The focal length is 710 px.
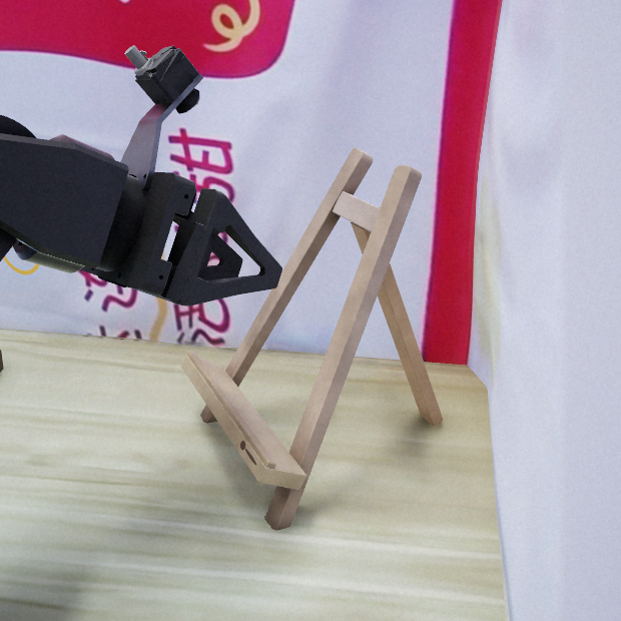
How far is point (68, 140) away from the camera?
0.371m

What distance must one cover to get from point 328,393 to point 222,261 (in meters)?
0.115

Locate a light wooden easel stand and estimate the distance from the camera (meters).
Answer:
(328, 387), 0.487 meters

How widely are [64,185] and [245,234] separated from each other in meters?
0.111

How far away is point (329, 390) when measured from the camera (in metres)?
0.486

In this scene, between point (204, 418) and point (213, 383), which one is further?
point (204, 418)

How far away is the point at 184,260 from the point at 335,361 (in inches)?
5.72

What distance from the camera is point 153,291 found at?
37.8cm

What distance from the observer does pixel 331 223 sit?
0.557 metres

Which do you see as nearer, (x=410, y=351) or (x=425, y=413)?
(x=410, y=351)

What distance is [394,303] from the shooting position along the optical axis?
557 millimetres

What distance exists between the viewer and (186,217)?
0.409 metres

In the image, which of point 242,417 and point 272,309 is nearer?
point 242,417

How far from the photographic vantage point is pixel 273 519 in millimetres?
493

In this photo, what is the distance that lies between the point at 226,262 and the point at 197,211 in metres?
0.083

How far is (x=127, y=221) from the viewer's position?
38.5cm

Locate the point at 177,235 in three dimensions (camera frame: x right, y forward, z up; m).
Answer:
(-0.075, 0.403, 0.042)

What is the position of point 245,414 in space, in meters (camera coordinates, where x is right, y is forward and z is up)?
(-0.049, 0.535, -0.078)
